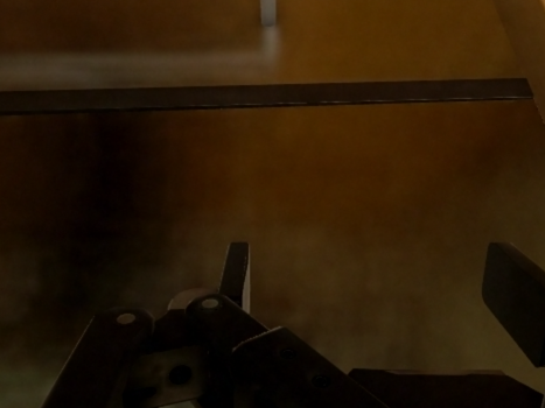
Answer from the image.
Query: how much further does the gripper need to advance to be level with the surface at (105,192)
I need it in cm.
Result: 9.2
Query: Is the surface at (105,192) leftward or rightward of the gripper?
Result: left
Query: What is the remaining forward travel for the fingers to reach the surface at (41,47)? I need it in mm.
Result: 176
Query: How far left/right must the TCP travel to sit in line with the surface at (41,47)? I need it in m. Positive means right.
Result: -0.183
